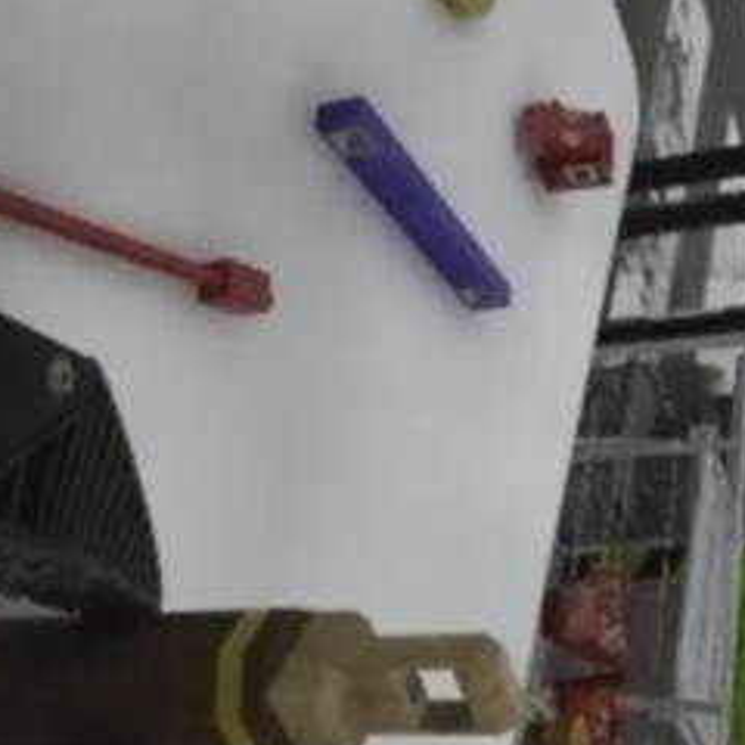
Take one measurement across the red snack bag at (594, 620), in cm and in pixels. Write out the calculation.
True size ~ 13.1 cm
Edges: (540, 620), (633, 620)
Apparent size = 633 - 540 = 93 px
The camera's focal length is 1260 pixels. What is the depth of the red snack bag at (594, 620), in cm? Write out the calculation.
Distance from the camera = focal length * true size / apparent size = 1260 * 13.1 / 93 = 177.5 cm
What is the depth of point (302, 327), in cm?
41.8
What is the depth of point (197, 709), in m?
0.175
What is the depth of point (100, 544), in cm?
16.5
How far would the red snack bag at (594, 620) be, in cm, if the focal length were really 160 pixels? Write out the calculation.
Distance from the camera = focal length * true size / apparent size = 160 * 13.1 / 93 = 22.5 cm
